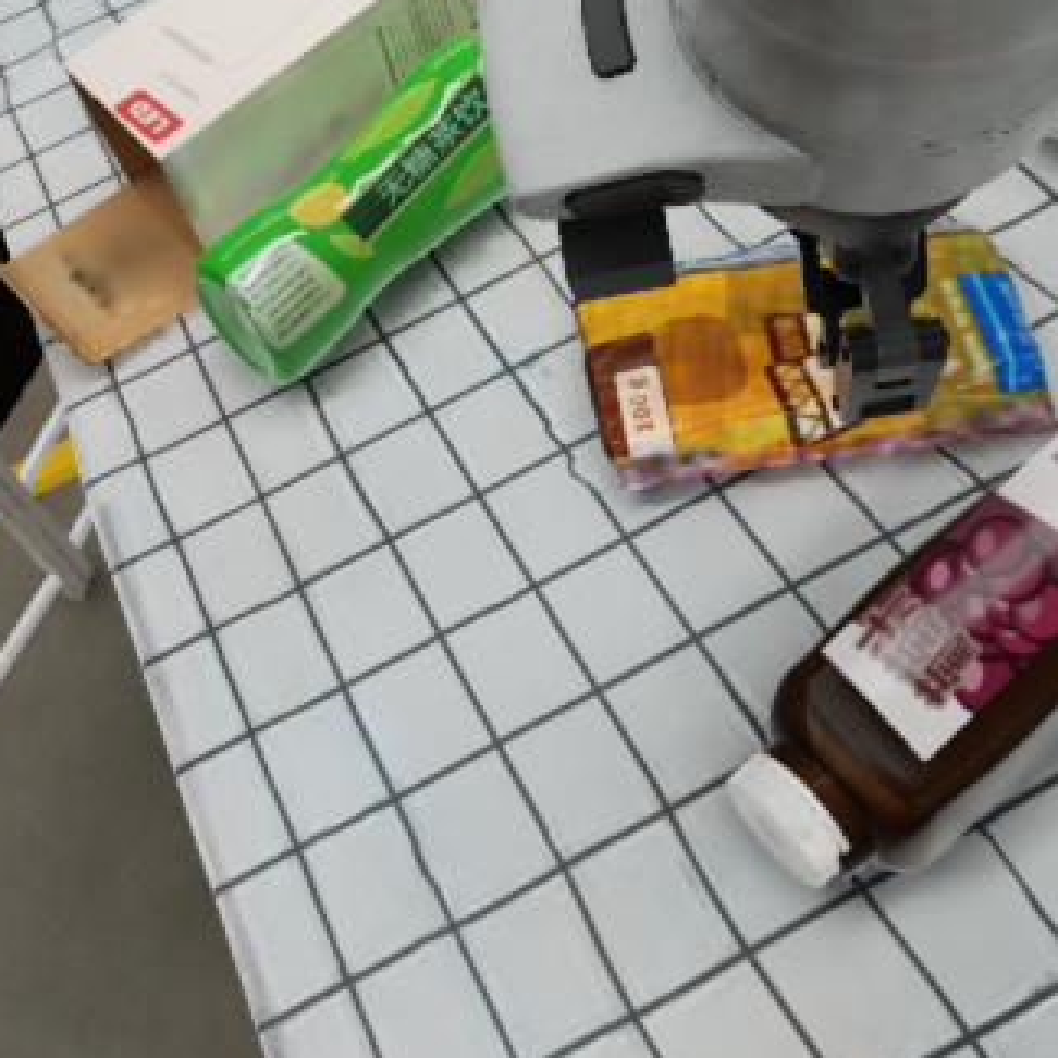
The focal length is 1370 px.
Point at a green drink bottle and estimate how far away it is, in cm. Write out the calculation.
Pixel: (269, 288)
Endpoints: (326, 160), (416, 260)
Apparent span = √((416 - 326)² + (260 - 160)²) = 135 px
Physical span ≈ 5.8 cm
Distance from the camera = focal length · physical span / apparent span = 1370 · 5.8 / 135 = 58.9 cm
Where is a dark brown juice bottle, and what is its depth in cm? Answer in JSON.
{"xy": [886, 726], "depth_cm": 39.5}
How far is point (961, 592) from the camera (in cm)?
40.6
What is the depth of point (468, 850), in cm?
44.7
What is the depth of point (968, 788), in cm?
38.4
